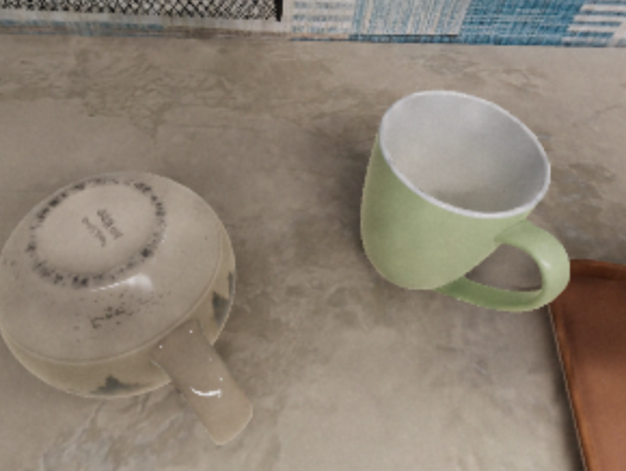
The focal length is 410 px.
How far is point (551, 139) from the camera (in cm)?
37.4
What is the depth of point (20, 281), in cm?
15.5
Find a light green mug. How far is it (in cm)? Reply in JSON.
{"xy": [426, 219], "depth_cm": 18.6}
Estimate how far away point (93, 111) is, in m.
0.33
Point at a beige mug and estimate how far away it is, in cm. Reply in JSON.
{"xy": [80, 299], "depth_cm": 15.1}
